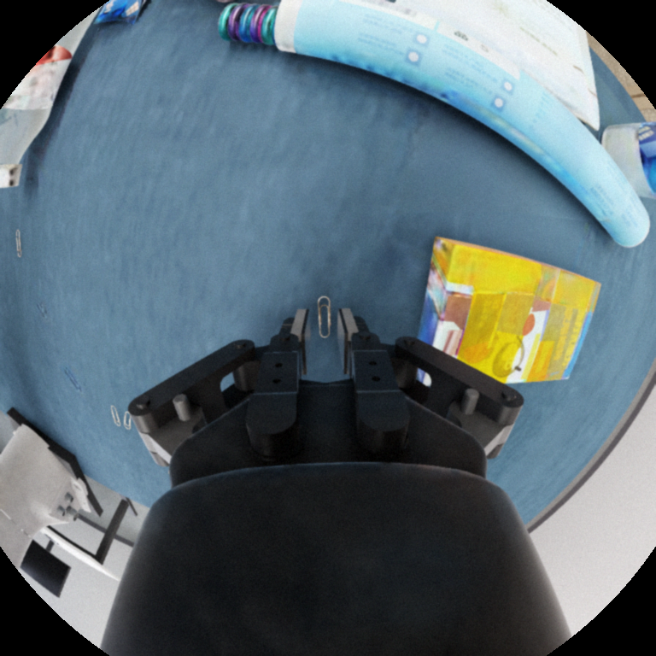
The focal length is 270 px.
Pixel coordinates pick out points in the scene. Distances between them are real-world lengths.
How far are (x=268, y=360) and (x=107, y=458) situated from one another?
0.340m

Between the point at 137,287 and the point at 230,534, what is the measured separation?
19.2 cm

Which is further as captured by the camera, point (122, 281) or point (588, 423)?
point (588, 423)

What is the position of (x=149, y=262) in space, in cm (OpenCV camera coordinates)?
(-12.0, -4.4, 15.1)

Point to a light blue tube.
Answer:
[558,148]

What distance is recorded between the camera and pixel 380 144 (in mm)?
129

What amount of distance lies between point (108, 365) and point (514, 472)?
47.3 centimetres

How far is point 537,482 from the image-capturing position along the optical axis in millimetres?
288

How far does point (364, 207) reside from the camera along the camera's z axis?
0.144 metres

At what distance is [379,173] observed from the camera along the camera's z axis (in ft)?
0.447

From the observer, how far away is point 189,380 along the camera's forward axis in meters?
0.084

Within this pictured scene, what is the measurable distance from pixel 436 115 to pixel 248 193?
0.124 metres

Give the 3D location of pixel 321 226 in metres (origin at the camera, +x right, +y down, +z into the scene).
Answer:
(-0.004, -0.058, 0.148)

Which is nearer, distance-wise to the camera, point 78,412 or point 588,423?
point 78,412

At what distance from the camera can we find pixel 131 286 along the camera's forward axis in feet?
0.514

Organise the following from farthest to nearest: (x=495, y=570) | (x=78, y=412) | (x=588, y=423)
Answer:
(x=588, y=423) → (x=78, y=412) → (x=495, y=570)

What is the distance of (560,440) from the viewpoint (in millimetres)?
248

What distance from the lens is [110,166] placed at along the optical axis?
0.121m
